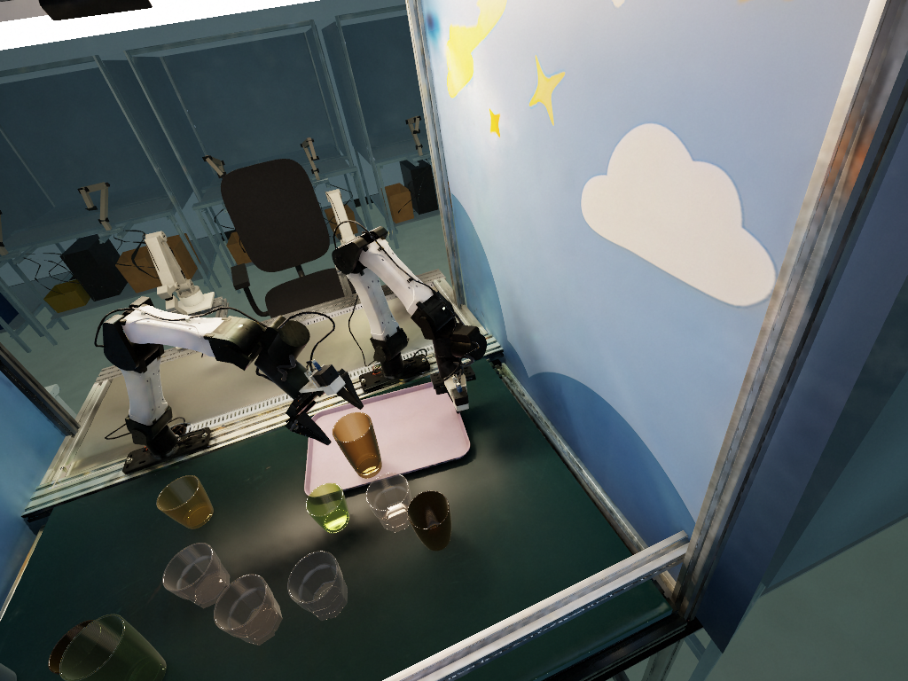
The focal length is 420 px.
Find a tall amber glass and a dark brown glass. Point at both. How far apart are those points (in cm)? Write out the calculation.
Tall amber glass: at (363, 457), depth ≈ 89.2 cm
Dark brown glass: at (424, 521), depth ≈ 81.6 cm
Offset in the image plane ≈ 16.7 cm
Depth offset = 89.2 - 81.6 = 7.6 cm
Straight-line distance = √(offset in the image plane² + depth offset²) = √(16.7² + 7.6²) = 18.3 cm
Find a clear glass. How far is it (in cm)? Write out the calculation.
Location: (245, 620)
Edge pixels: (221, 593), (280, 622)
Apparent size = √((280 - 221)² + (622 - 593)²) = 66 px
True size ≈ 11.0 cm
Depth = focal length × true size / apparent size = 420 × 11.0 / 66 = 70.0 cm
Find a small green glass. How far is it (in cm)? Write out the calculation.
Location: (326, 497)
Edge pixels: (317, 486), (339, 531)
Apparent size = √((339 - 317)² + (531 - 486)²) = 50 px
True size ≈ 9.8 cm
Depth = focal length × true size / apparent size = 420 × 9.8 / 50 = 82.3 cm
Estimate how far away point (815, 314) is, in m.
0.361
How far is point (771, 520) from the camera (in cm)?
49.0
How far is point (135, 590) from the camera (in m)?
0.818
